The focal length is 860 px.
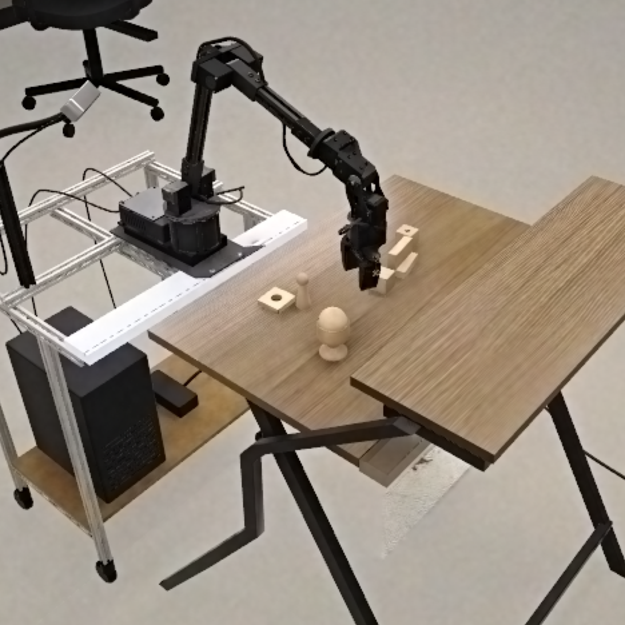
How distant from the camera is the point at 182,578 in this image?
1.702 meters

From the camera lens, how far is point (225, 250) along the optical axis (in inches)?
59.61

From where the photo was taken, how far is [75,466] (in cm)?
160.2

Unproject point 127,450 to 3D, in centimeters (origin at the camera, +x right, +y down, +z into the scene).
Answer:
(-37.0, 27.7, 173.5)

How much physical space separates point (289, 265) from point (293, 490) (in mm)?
390

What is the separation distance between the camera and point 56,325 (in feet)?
5.733

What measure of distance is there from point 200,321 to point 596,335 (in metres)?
0.591

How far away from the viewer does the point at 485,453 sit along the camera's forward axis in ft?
3.090

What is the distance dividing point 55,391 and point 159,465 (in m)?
0.428

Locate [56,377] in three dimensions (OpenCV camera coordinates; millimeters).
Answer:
(-430, 109, 1455)

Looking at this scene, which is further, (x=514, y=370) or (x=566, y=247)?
(x=566, y=247)

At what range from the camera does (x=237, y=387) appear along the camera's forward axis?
123.4cm

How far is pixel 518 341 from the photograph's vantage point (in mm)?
1082

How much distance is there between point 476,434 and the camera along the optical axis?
0.958m

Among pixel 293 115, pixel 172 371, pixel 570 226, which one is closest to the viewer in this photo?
pixel 293 115

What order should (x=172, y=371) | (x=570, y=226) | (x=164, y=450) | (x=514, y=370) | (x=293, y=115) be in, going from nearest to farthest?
(x=514, y=370) → (x=293, y=115) → (x=570, y=226) → (x=164, y=450) → (x=172, y=371)

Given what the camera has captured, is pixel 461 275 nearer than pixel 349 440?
No

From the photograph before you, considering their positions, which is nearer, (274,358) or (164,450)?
(274,358)

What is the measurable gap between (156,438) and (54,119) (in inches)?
31.17

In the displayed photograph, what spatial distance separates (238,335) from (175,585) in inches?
27.16

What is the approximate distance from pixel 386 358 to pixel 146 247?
628mm

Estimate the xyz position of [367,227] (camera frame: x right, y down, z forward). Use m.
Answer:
(0.079, -0.121, 1.227)

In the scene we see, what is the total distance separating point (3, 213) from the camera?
137.0cm
